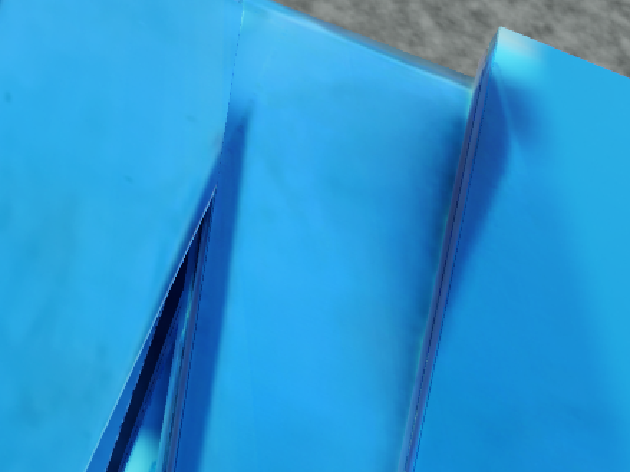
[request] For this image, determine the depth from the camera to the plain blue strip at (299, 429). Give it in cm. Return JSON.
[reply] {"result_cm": 105.1}
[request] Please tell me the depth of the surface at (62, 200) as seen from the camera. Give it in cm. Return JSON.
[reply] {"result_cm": 107.3}
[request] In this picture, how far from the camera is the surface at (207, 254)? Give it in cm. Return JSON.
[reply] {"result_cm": 108.1}
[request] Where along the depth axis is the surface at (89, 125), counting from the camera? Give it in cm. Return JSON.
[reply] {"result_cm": 109.5}
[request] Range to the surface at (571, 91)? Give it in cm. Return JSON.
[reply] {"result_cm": 116.0}
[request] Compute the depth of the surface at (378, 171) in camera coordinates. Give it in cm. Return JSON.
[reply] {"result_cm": 112.9}
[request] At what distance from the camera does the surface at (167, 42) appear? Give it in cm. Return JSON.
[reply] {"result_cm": 113.0}
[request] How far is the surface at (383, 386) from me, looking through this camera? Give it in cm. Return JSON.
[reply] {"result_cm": 107.4}
